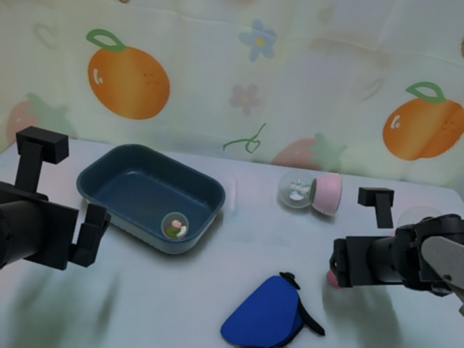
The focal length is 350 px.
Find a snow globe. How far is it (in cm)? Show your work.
Location: (301, 195)
Edge pixels: (279, 182), (341, 196)
Span in pixels = √((341 - 279)² + (196 - 182)²) = 64 px
Actual span ≈ 11.9 cm
Depth = focal length · actual span / span in pixels = 350 · 11.9 / 64 = 65.1 cm
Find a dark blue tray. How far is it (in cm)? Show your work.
Location: (125, 180)
Edge pixels: (127, 231), (169, 157)
Span in pixels = √((169 - 127)² + (231 - 157)²) = 85 px
Actual span ≈ 16.4 cm
Depth = focal length · actual span / span in pixels = 350 · 16.4 / 85 = 67.5 cm
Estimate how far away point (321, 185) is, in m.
0.671
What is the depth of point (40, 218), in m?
0.353
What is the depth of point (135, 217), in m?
0.645
